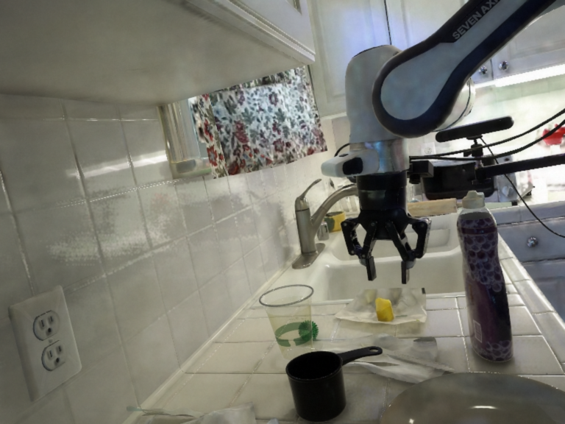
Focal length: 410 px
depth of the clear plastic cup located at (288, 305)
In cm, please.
about 65.7 cm

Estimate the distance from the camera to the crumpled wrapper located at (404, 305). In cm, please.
about 80.5 cm

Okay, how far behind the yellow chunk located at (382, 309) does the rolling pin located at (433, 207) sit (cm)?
about 83.2 cm

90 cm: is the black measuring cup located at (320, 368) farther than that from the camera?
no

